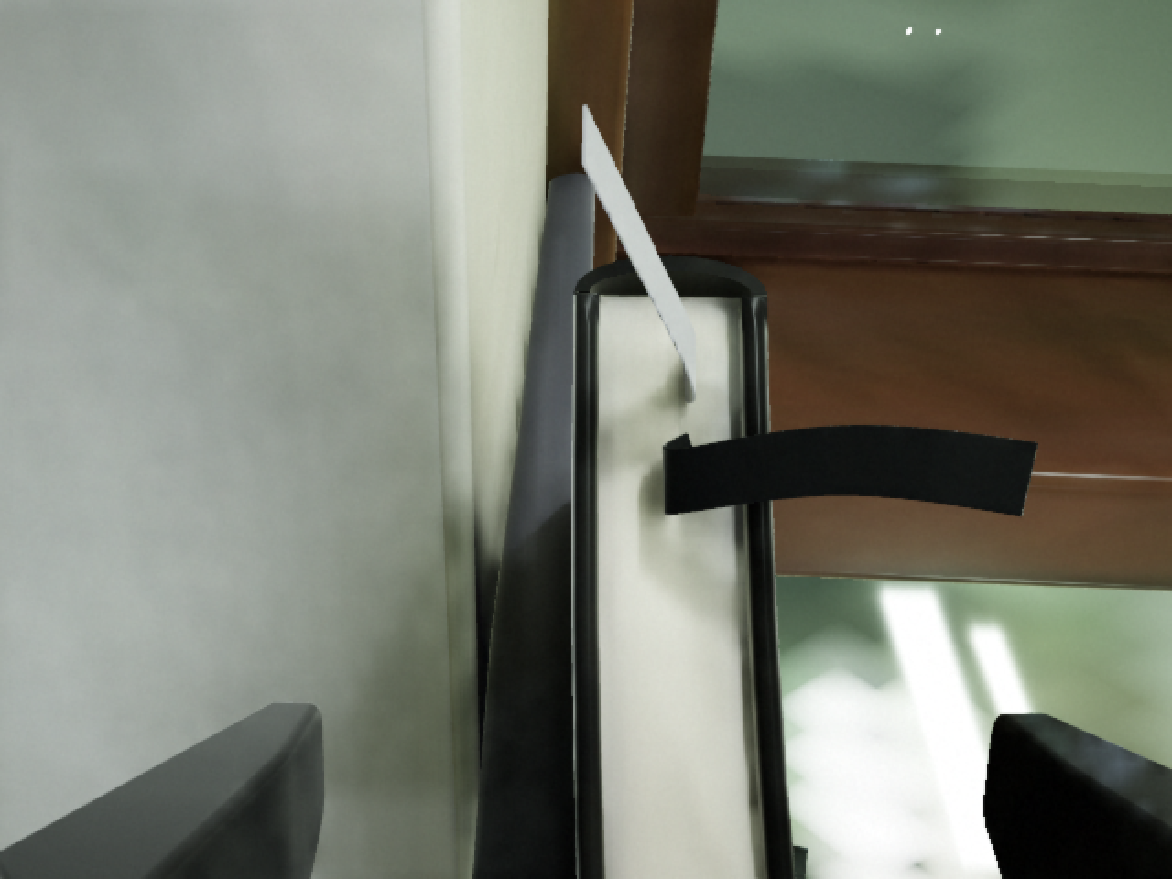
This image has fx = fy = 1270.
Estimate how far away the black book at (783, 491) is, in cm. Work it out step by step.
Real size: about 3.5 cm
Endpoints: (571, 491), (1027, 491)
Size in pixels = 1027 - 571 = 456 px
Distance = focal length * real size / size in pixels = 1270 * 3.5 / 456 = 9.7 cm
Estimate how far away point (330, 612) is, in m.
0.136
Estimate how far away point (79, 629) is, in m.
0.138
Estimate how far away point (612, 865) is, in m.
0.094
